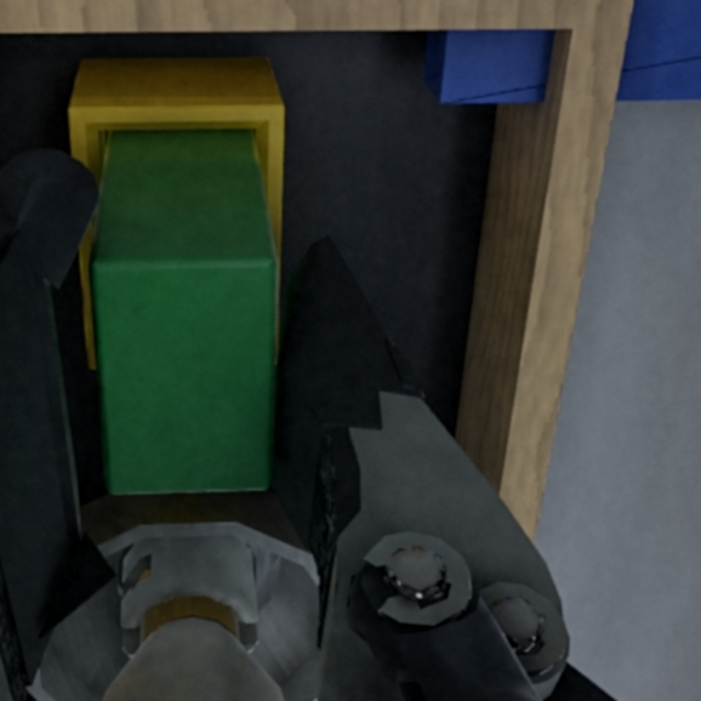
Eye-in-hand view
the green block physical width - 1.9 centimetres
